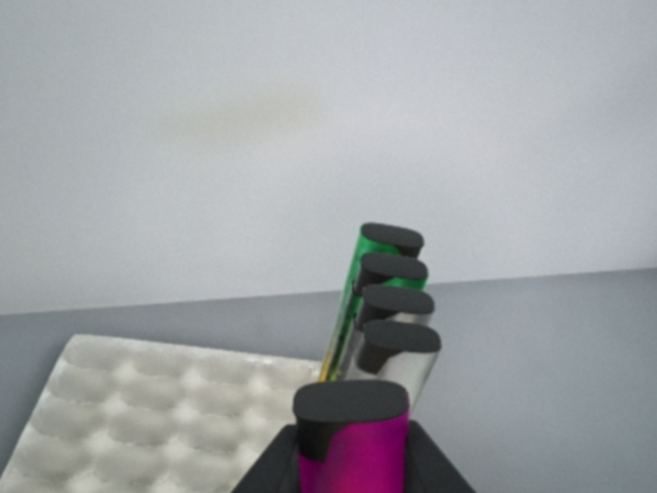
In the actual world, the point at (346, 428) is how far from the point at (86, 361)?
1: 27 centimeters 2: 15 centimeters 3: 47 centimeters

2

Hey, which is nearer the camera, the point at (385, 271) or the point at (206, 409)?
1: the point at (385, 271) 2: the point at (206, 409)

1

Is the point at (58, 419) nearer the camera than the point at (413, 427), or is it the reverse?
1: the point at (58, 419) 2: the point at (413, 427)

2

